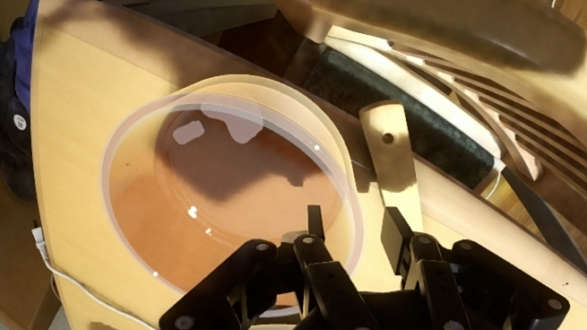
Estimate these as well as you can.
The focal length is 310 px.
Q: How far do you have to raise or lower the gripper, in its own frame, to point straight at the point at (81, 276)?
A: In the tool frame, the vertical correction needed to align with the point at (81, 276) is 15.8 centimeters down.
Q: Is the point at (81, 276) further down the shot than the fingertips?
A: Yes.
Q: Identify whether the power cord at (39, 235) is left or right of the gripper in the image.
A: That's left.
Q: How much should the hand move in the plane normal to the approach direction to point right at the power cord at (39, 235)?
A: You'd move 40.8 centimeters to the left and 10.7 centimeters down.
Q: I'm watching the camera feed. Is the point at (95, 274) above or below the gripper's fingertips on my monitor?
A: In the photo, the point at (95, 274) is below the gripper's fingertips.
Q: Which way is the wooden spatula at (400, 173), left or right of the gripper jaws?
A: Right, I think.
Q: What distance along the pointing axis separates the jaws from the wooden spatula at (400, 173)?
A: 2.6 centimeters or so.
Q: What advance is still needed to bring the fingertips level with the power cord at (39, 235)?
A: Estimated 13.9 centimeters.
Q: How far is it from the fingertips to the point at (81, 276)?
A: 38.8 centimeters in a straight line.
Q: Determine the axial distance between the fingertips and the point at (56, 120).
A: 6.2 centimeters.
